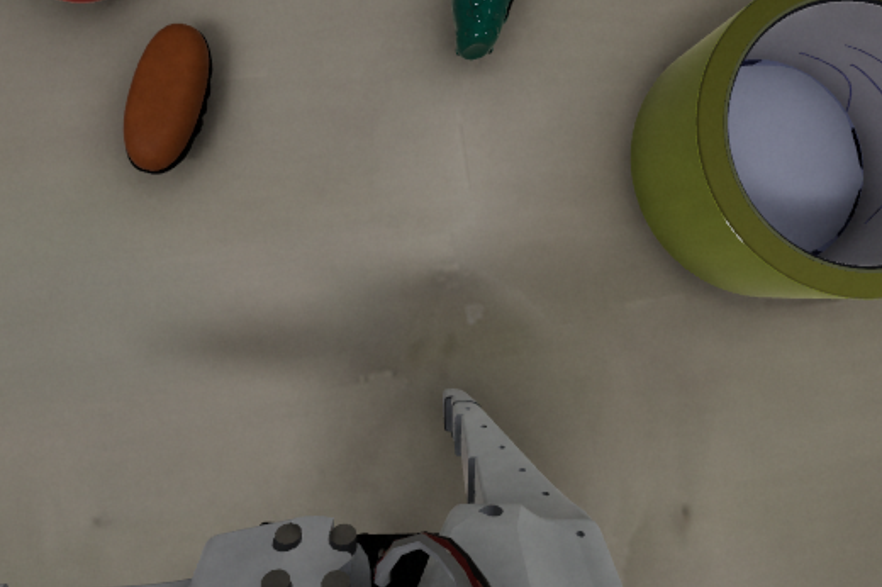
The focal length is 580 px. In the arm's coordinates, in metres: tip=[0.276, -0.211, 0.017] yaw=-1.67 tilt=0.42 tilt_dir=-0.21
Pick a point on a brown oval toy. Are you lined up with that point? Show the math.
Brown oval toy: pixel (153, 126)
Where the gripper would land: (398, 388)
Offset right in the image ≈ -0.078 m
Offset up in the image ≈ 0.085 m
Image right, in the arm's axes = (cos(yaw), sin(yaw)) = (cos(-1.67), sin(-1.67)) = (-0.099, -0.995)
Image up, in the arm's axes = (-sin(yaw), cos(yaw)) = (0.995, -0.099)
Move = offset right · image right + offset up · image up = -0.078 · (-0.099, -0.995) + 0.085 · (0.995, -0.099) = (0.092, 0.069) m
New position = tip + move = (0.276, -0.211) + (0.092, 0.069) = (0.368, -0.142) m
Length of the move = √(0.092² + 0.069²) = 0.115 m
Lined up (within 0.02 m)? 0.115 ≥ 0.02, so no
